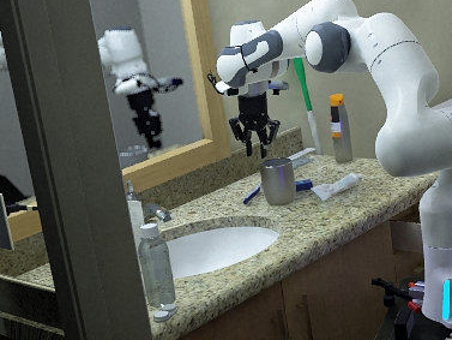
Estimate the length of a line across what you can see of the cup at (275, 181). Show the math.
Actual size ~ 8.2 cm
Edges: (262, 184), (294, 179)
Apparent size = sqrt((294 - 262)**2 + (184 - 179)**2) = 32 px
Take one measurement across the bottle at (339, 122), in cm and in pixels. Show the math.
Actual size ~ 20.0 cm
Edges: (336, 93), (344, 163)
Apparent size = sqrt((344 - 336)**2 + (163 - 93)**2) = 70 px
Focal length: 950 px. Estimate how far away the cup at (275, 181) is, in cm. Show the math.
Distance from the camera = focal length * actual size / apparent size = 950 * 8.2 / 32 = 243.4 cm
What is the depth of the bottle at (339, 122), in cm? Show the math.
Distance from the camera = focal length * actual size / apparent size = 950 * 20.0 / 70 = 271.4 cm
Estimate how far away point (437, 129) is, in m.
1.682
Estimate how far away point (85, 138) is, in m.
1.513
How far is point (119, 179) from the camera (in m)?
1.570
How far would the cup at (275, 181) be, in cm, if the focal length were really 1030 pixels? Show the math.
Distance from the camera = focal length * actual size / apparent size = 1030 * 8.2 / 32 = 263.9 cm
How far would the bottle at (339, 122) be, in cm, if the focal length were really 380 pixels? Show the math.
Distance from the camera = focal length * actual size / apparent size = 380 * 20.0 / 70 = 108.6 cm
